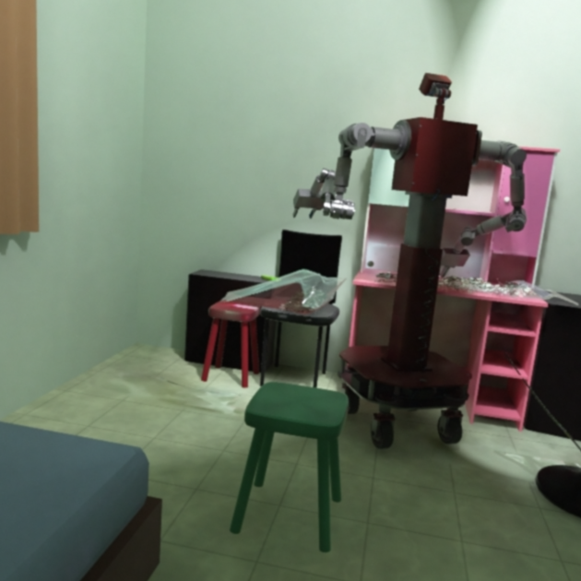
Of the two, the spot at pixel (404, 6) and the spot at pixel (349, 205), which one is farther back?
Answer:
the spot at pixel (404, 6)
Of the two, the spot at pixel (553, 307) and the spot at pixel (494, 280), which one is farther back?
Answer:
the spot at pixel (494, 280)
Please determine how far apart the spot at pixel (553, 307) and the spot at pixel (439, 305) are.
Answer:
0.63 m
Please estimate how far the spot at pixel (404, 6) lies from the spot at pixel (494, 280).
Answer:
1.50 m
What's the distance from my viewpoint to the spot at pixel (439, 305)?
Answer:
3.07 m
